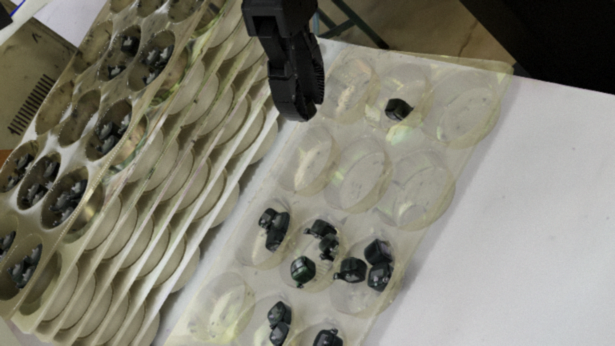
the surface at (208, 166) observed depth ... 1.4 m
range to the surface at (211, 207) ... 1.4 m
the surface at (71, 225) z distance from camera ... 1.2 m
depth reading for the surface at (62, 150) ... 1.4 m
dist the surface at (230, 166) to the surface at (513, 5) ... 0.6 m
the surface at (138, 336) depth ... 1.3 m
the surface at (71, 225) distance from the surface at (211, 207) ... 0.3 m
